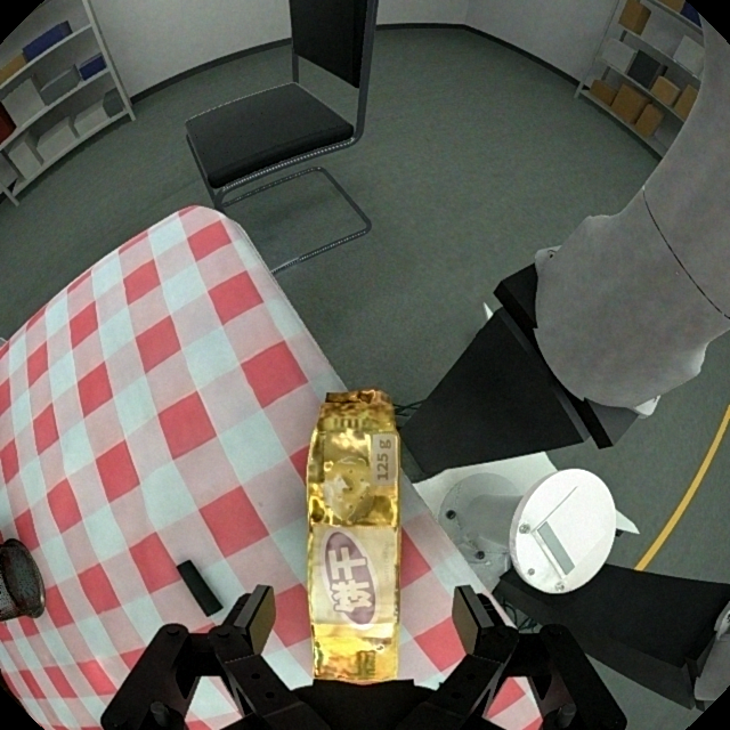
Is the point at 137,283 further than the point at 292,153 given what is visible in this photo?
No

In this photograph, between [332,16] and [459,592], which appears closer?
[459,592]

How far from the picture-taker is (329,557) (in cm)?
16.1

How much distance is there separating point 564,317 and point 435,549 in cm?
19.3

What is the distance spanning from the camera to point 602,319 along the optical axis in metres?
0.184

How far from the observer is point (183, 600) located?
0.590ft

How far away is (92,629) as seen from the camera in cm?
16.0

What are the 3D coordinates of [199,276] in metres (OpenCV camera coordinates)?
(-0.154, -0.082, 0.277)

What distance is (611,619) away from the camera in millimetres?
316

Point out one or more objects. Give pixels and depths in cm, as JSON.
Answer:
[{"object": "gold biscuit package", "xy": [350, 587], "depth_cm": 15.5}, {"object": "black marker cap", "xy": [201, 586], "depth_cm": 18.0}]

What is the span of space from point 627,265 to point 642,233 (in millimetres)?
23

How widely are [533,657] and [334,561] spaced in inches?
4.48

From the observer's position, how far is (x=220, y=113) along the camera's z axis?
0.794m

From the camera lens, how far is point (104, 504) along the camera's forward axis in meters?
0.201

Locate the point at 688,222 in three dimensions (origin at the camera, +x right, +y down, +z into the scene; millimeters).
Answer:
(162, -71, 100)

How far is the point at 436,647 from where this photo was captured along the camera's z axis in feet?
0.577

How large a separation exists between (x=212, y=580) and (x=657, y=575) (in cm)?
63.9
